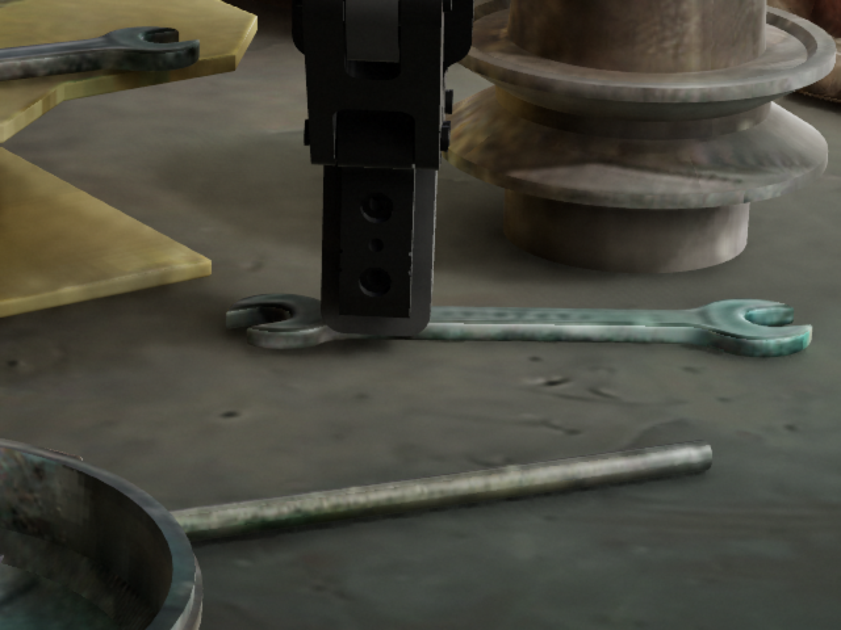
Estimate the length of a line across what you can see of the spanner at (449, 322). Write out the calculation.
Actual size ≈ 12.0 cm
Endpoints: (226, 318), (811, 329)
Apparent size = √((811 − 226)² + (329 − 318)²) = 585 px
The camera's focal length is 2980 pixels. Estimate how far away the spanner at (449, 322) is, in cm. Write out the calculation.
Depth = focal length × actual size / apparent size = 2980 × 12.0 / 585 = 61.1 cm
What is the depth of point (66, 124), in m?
0.74
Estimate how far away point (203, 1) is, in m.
0.66
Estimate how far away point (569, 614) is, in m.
0.49
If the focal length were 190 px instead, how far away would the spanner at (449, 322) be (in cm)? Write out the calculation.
Depth = focal length × actual size / apparent size = 190 × 12.0 / 585 = 3.9 cm
